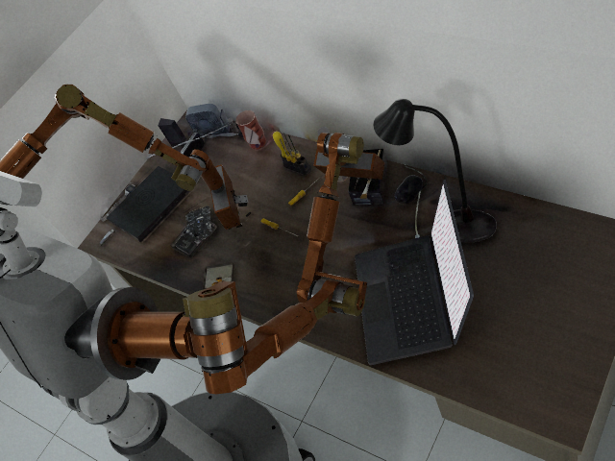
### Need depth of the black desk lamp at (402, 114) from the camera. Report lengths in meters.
1.45

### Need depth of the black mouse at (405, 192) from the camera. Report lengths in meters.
1.83

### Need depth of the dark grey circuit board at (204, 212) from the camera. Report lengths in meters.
2.01

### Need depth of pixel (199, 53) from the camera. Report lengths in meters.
2.03

